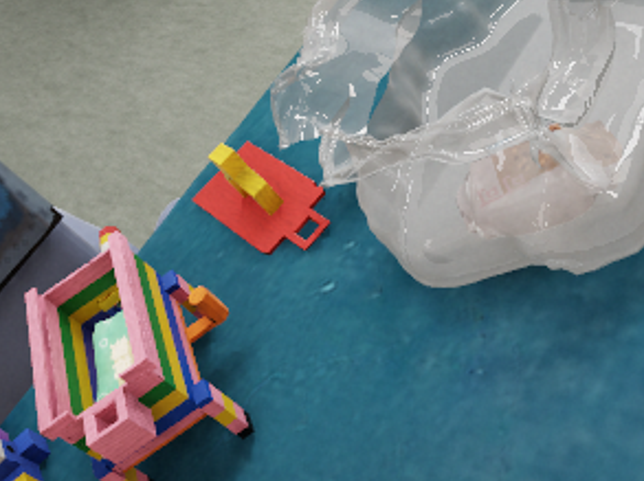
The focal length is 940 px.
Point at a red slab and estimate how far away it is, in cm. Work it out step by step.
Pixel: (256, 183)
Endpoints: (208, 157), (316, 238)
Span in the image = √((316 − 208)² + (238 − 157)²) = 135 px
Actual span ≈ 11.1 cm
Distance = focal length × actual span ÷ span in the image = 940 × 11.1 ÷ 135 = 77.3 cm
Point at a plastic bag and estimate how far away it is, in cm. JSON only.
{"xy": [480, 150], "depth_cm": 54.6}
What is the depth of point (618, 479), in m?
0.519
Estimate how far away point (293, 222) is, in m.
0.759
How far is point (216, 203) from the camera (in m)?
0.818
